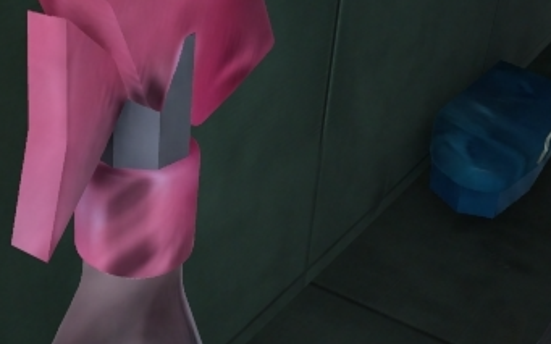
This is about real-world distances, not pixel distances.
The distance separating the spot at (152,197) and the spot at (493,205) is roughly 31.7 cm.
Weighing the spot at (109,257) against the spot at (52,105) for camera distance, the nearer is the spot at (52,105).
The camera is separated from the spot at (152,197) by 22.5 cm.
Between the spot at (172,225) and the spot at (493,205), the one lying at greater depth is the spot at (493,205).
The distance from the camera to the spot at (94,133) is 20.8 cm.
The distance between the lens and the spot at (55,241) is 20.9 cm.
